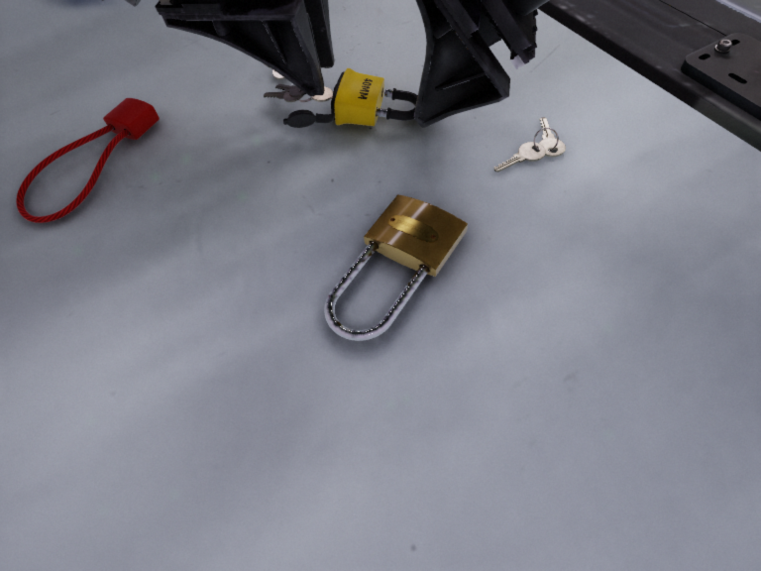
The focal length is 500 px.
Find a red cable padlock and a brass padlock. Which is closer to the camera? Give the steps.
Red cable padlock: at (129, 113), depth ≈ 43.0 cm
Brass padlock: at (398, 228), depth ≈ 33.8 cm
Depths: 33.8 < 43.0
Closer to the camera: brass padlock
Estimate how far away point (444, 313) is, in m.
0.318
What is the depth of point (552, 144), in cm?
39.1
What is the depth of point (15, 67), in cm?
52.3
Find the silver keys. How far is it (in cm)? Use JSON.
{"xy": [545, 148], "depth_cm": 38.9}
